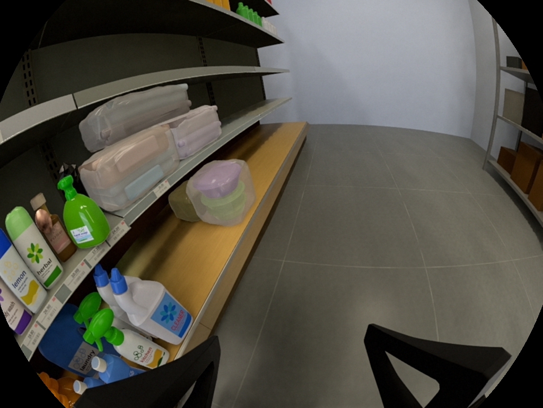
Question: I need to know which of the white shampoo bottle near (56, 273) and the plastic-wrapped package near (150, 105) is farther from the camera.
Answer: The plastic-wrapped package

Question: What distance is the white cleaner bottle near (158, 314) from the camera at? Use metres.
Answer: Approx. 0.329m

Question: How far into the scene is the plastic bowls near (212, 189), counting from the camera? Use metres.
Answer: Approx. 0.619m

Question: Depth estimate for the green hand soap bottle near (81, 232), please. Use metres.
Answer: Approx. 0.246m

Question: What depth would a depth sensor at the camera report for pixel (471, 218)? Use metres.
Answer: Approx. 0.709m

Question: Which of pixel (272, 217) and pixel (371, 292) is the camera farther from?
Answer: Pixel (272, 217)

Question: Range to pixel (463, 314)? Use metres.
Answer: Approx. 0.388m

